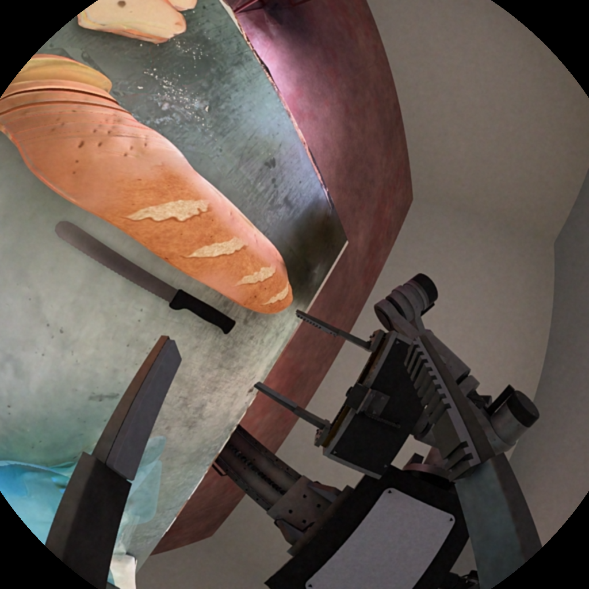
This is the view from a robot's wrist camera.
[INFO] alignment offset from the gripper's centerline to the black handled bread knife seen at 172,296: left by 15.5 cm, down by 8.2 cm
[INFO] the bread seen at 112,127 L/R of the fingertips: left
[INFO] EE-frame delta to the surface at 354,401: right by 5.7 cm, down by 13.1 cm, forward by 6.8 cm
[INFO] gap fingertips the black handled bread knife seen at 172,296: 25.2 cm
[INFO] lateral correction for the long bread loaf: left
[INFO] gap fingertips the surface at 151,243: 18.7 cm
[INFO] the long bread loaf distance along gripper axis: 14.6 cm
